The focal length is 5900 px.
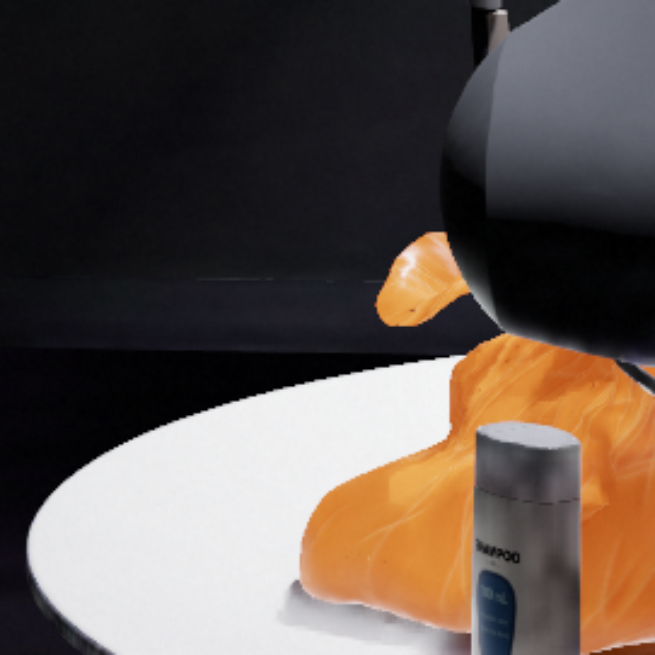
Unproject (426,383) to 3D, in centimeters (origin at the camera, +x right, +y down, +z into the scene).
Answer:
(4.8, 2.7, 282.9)

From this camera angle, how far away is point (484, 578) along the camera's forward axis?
221.2cm

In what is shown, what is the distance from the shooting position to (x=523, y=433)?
220.5cm

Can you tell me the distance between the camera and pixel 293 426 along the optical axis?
2734 millimetres

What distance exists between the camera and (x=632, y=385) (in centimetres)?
234.0

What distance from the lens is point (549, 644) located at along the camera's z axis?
2198 mm

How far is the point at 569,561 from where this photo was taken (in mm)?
2197

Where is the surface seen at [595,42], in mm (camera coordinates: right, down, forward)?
(79, -84, 1749)

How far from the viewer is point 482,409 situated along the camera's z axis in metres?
2.41

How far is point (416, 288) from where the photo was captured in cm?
241.2

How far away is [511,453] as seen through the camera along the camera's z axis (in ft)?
7.19

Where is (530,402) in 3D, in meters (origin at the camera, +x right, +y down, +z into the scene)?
(0.082, 0.030, 2.390)
